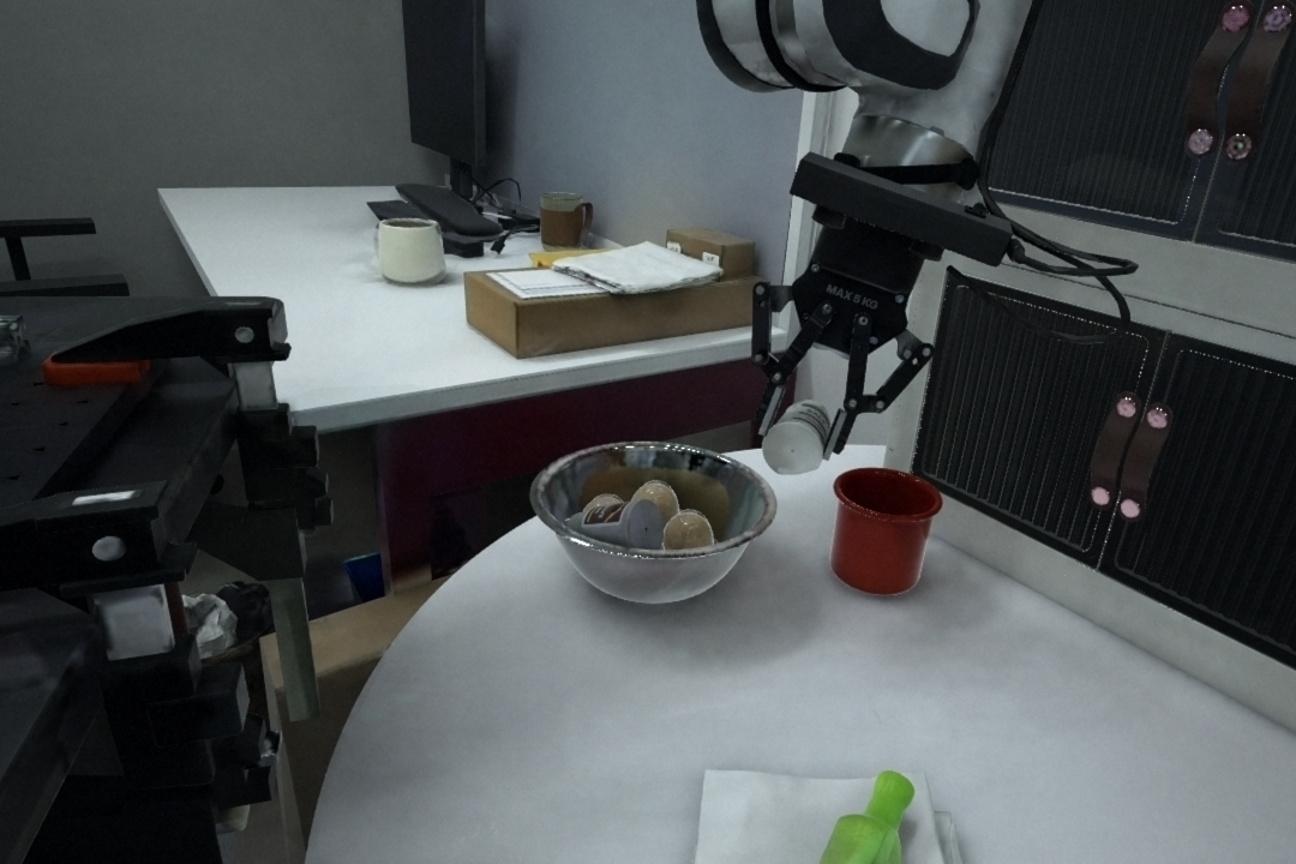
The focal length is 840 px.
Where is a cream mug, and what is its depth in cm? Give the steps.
Pixel: (417, 262)
Edges: (377, 256), (442, 246)
Apparent size = √((442 − 377)² + (256 − 246)²) = 66 px
Physical size ≈ 11.0 cm
Depth = focal length × physical size / apparent size = 840 × 11.0 / 66 = 140.0 cm
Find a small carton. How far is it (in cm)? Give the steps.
Pixel: (684, 239)
Edges: (666, 242), (753, 266)
Apparent size = √((753 − 666)² + (266 − 242)²) = 90 px
Physical size ≈ 15.0 cm
Depth = focal length × physical size / apparent size = 840 × 15.0 / 90 = 140.0 cm
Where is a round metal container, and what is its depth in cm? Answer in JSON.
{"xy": [684, 468], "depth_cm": 76.9}
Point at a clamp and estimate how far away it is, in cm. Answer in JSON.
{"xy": [274, 485], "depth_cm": 46.6}
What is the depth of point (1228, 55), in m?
0.533
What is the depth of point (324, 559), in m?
1.982
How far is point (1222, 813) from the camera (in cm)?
52.2
